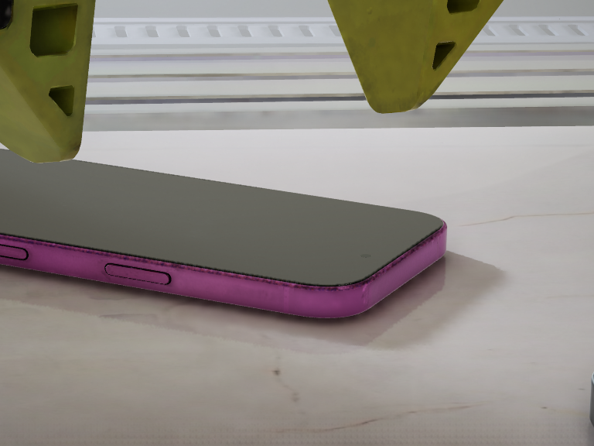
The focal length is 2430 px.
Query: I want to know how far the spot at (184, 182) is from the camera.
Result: 645 millimeters.
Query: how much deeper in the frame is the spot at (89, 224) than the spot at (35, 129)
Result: 148 millimeters.
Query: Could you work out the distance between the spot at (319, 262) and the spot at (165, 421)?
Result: 91 millimeters.
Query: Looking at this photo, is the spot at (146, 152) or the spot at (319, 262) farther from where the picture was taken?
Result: The spot at (146, 152).
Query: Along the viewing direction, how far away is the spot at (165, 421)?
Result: 502 millimeters.
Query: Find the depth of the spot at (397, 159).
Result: 706 millimeters.
